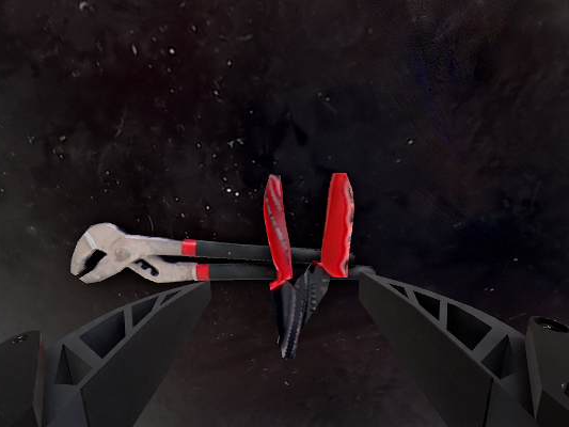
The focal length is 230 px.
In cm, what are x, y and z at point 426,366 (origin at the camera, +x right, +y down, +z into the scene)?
(4.5, 5.0, 7.3)

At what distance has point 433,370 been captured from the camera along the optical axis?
7.0 centimetres

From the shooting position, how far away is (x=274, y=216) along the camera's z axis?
0.166 meters

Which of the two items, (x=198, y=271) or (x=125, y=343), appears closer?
(x=125, y=343)

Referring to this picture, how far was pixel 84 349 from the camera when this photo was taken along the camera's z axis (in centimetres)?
6.1

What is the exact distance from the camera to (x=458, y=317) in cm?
8.0

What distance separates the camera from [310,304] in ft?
0.558

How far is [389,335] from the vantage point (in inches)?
3.74

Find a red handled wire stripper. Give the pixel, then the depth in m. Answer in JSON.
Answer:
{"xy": [289, 318], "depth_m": 0.167}

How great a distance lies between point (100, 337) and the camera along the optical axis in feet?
0.240

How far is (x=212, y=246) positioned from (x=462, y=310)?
0.508 feet

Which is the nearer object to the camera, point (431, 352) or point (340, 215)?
point (431, 352)

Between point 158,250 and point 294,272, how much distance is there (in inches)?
4.39

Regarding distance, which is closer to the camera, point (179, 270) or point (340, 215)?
point (340, 215)

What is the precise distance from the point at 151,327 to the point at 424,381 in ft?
0.301

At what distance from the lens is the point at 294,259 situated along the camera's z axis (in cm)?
17.9

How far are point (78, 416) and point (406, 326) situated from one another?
0.318 feet

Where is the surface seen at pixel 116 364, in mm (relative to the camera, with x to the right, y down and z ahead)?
(-45, 41, 59)

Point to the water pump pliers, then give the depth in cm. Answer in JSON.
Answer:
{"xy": [103, 239], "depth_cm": 18.2}
